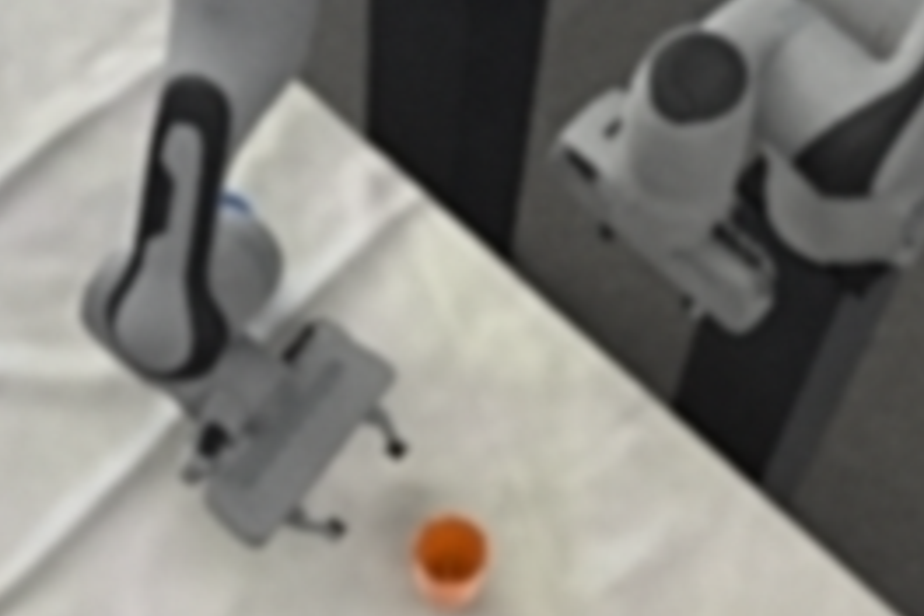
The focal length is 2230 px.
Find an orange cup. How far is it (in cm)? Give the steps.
Pixel: (453, 537)
Edge pixels: (434, 603), (462, 518)
Size in pixels = sqrt((462 - 434)**2 + (603 - 518)**2) = 89 px
Real size ~ 7.9 cm
Distance = focal length * real size / size in pixels = 2230 * 7.9 / 89 = 197.9 cm
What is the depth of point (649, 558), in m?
2.030
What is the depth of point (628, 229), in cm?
164.0
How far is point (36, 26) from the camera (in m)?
2.179
